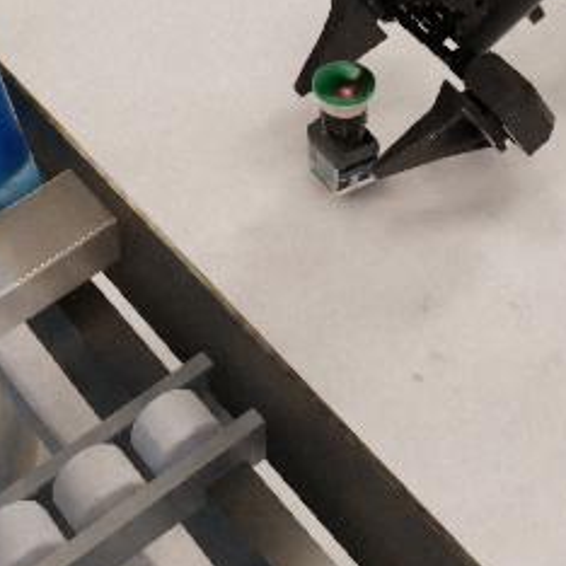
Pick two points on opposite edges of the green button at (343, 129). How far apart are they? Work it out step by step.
Physical size ≈ 3.9 cm
Endpoints: (307, 129), (367, 129)
Apparent size = 367 − 307 = 60 px
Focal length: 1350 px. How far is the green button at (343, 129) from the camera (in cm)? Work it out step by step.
Distance = focal length × physical size / apparent size = 1350 × 3.9 / 60 = 87.8 cm
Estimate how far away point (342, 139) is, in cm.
83.8
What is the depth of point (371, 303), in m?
0.792
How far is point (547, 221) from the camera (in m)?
0.833
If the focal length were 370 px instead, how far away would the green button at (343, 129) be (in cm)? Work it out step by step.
Distance = focal length × physical size / apparent size = 370 × 3.9 / 60 = 24.1 cm
